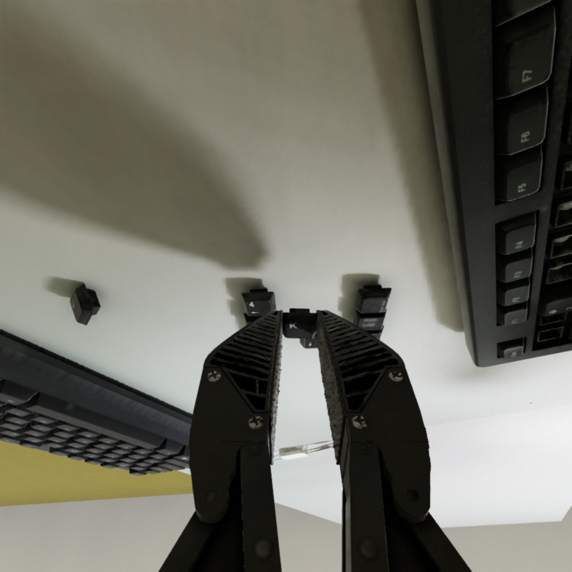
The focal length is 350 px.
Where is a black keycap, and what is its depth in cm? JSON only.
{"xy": [367, 295], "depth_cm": 18.7}
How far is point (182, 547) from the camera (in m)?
0.08
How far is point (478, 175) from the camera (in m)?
0.12
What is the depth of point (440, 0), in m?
0.08
